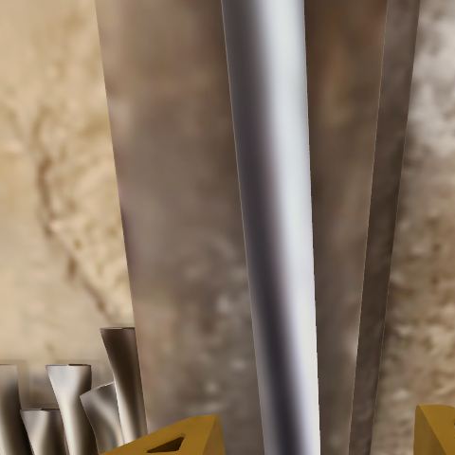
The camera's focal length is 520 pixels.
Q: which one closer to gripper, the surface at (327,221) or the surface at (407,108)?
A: Closest is the surface at (327,221).
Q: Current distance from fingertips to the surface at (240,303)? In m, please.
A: I'd put it at 0.026 m.
